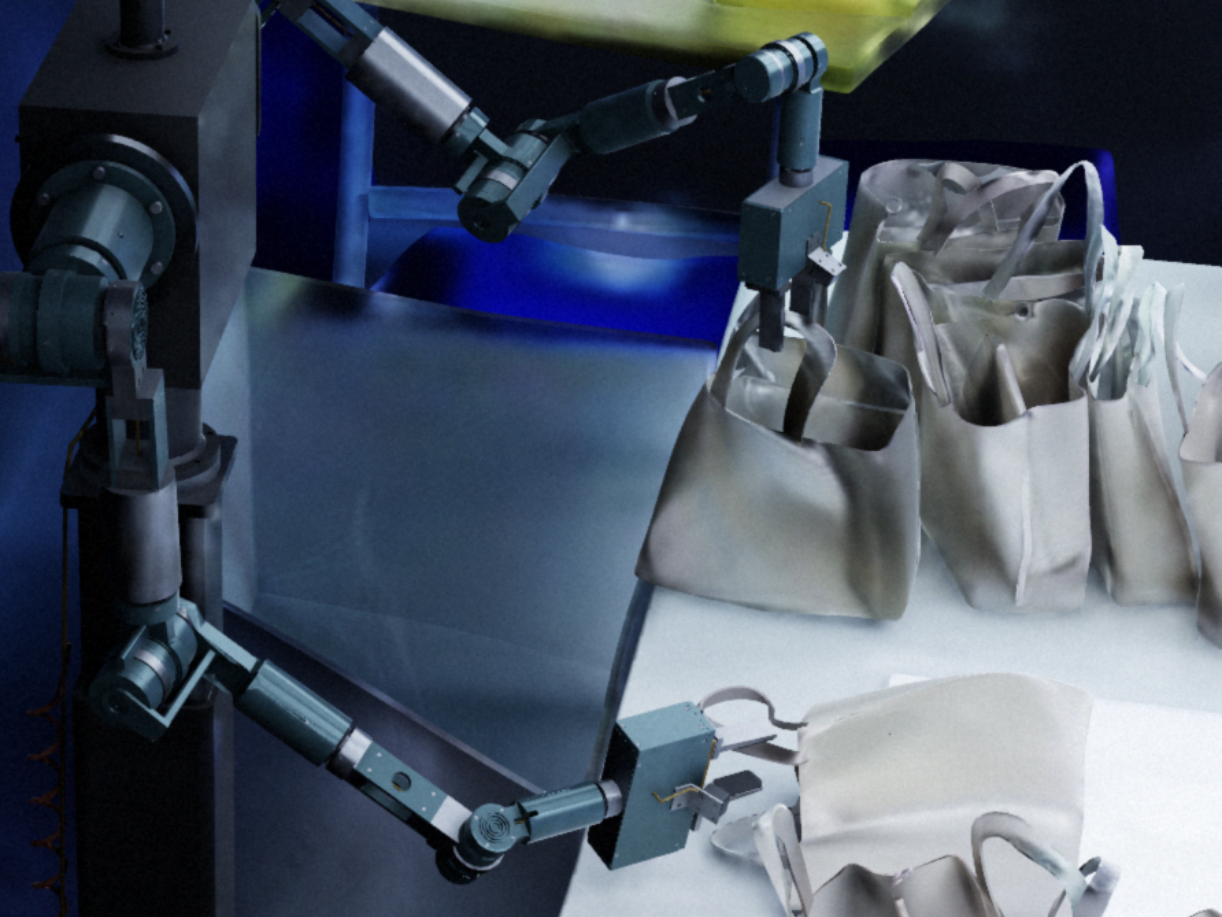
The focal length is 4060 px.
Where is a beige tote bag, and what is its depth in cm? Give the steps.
Position in the image: (826, 514)
Opposite edges: (763, 611), (848, 346)
Apparent size = sqrt((848 - 763)**2 + (611 - 346)**2) = 278 px
Actual size ~ 29.3 cm
Depth = focal length * actual size / apparent size = 4060 * 29.3 / 278 = 427.9 cm
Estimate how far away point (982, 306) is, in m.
4.372
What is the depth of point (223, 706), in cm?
402.9
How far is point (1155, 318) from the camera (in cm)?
422.7
